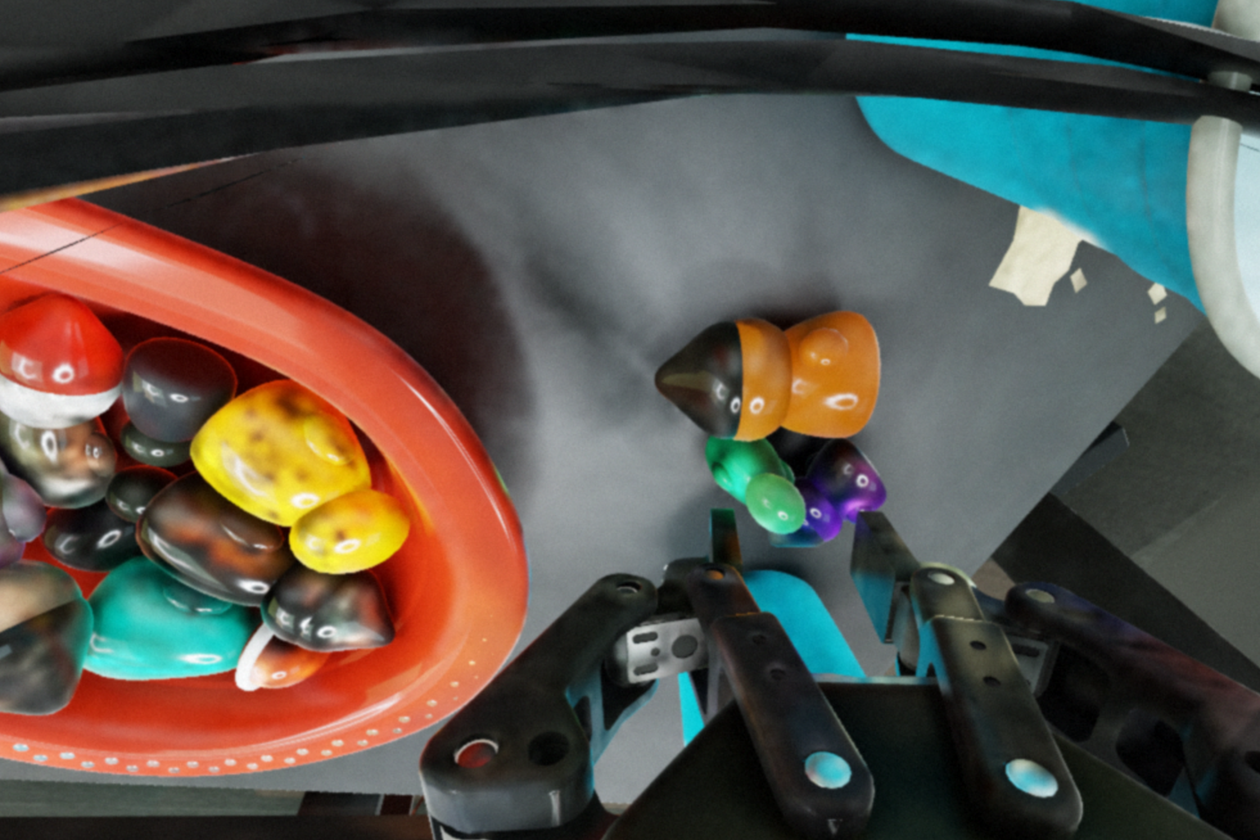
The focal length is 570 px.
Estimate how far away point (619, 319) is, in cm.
16.6
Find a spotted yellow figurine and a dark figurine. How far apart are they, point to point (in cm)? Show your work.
Spotted yellow figurine: at (289, 433), depth ≈ 14.2 cm
Dark figurine: at (186, 393), depth ≈ 13.7 cm
Gap in the image plane ≈ 2.3 cm
Depth gap = 14.2 − 13.7 = 0.5 cm
Distance = √(gap in the image plane² + depth gap²) = √(2.3² + 0.5²) = 2.4 cm
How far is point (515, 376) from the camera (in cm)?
17.1
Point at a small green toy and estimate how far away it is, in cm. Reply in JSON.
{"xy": [745, 469], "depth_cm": 17.8}
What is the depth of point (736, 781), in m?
0.078
